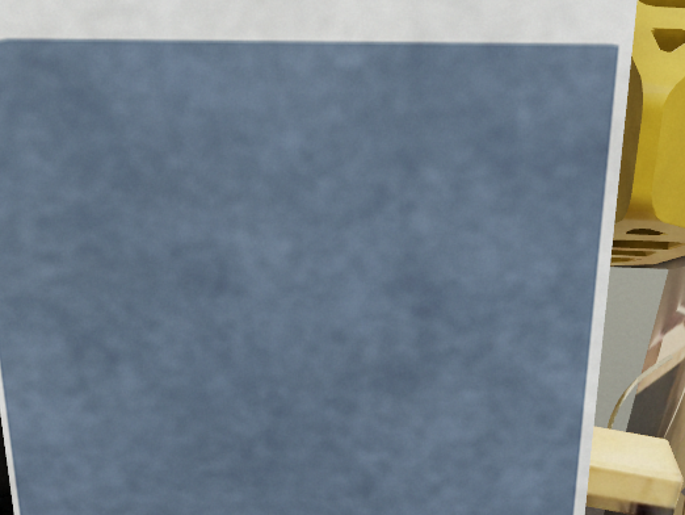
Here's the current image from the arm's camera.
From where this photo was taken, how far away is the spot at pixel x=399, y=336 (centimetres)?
Roughly 12 centimetres from the viewpoint.
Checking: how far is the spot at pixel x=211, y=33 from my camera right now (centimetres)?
I'd estimate 10 centimetres.
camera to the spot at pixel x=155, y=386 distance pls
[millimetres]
Close to 118 millimetres.
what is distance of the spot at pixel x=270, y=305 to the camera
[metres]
Roughly 0.11 metres from the viewpoint.
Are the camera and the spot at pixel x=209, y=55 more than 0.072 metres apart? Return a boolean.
True
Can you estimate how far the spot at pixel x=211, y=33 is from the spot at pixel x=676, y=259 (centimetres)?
Best guess: 8 centimetres.
